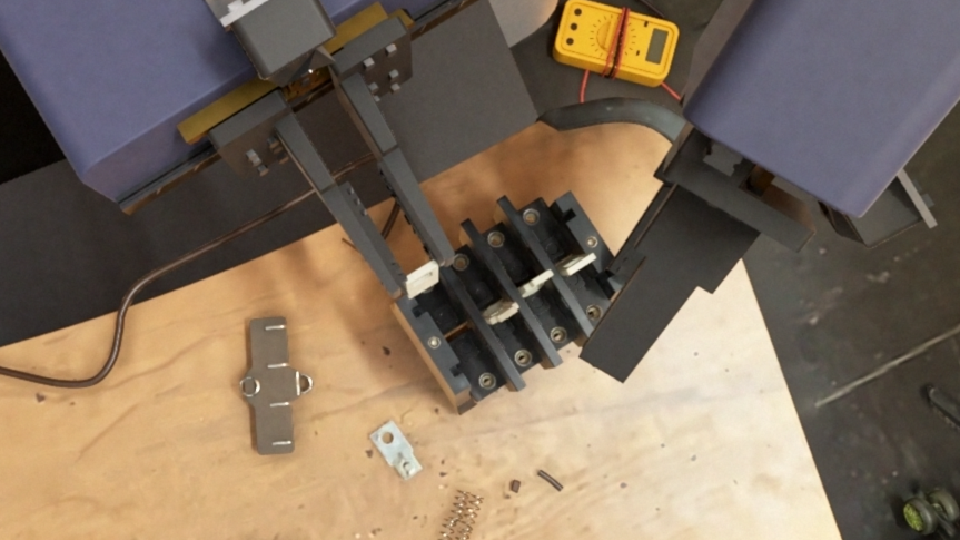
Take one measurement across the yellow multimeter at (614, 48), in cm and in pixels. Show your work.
Actual size ≈ 15.5 cm
Endpoints: (553, 50), (673, 48)
Apparent size = √((673 - 553)² + (50 - 48)²) = 120 px
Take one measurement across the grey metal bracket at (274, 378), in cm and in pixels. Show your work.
Actual size ≈ 6.1 cm
Endpoints: (257, 318), (294, 449)
Apparent size = √((294 - 257)² + (449 - 318)²) = 136 px
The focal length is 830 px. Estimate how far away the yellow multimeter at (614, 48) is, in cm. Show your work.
Distance = focal length × actual size / apparent size = 830 × 15.5 / 120 = 107.2 cm
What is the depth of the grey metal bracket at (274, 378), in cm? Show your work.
Distance = focal length × actual size / apparent size = 830 × 6.1 / 136 = 37.2 cm
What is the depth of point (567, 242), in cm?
33.6
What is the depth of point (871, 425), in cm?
106.8
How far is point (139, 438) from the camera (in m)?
0.377
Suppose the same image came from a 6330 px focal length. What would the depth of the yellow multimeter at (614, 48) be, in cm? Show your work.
Distance = focal length × actual size / apparent size = 6330 × 15.5 / 120 = 817.6 cm
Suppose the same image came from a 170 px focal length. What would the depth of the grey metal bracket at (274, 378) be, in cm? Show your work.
Distance = focal length × actual size / apparent size = 170 × 6.1 / 136 = 7.6 cm
